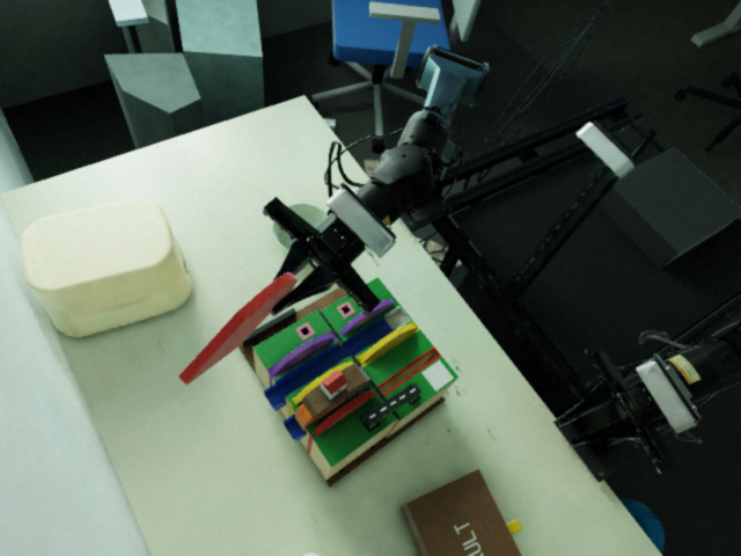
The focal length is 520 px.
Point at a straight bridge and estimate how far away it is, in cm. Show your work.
Location: (411, 389)
Endpoints: (365, 422), (418, 388)
Apparent size = √((418 - 365)² + (422 - 388)²) = 63 px
Actual size ≈ 10.1 cm
Distance = focal length × actual size / apparent size = 520 × 10.1 / 63 = 83.4 cm
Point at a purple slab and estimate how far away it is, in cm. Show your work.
Location: (312, 344)
Endpoints: (271, 371), (331, 333)
Apparent size = √((331 - 271)² + (371 - 333)²) = 71 px
Actual size ≈ 11.4 cm
Distance = focal length × actual size / apparent size = 520 × 11.4 / 71 = 83.5 cm
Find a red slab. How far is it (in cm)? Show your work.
Location: (270, 293)
Endpoints: (184, 383), (292, 274)
Apparent size = √((292 - 184)² + (383 - 274)²) = 153 px
Actual size ≈ 13.9 cm
Distance = focal length × actual size / apparent size = 520 × 13.9 / 153 = 47.2 cm
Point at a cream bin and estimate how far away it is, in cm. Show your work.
Location: (81, 295)
Endpoints: (89, 208), (121, 326)
Apparent size = √((121 - 89)² + (326 - 208)²) = 122 px
Actual size ≈ 21.5 cm
Distance = focal length × actual size / apparent size = 520 × 21.5 / 122 = 91.6 cm
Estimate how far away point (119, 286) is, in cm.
86.9
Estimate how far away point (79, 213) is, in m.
0.90
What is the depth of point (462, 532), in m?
0.82
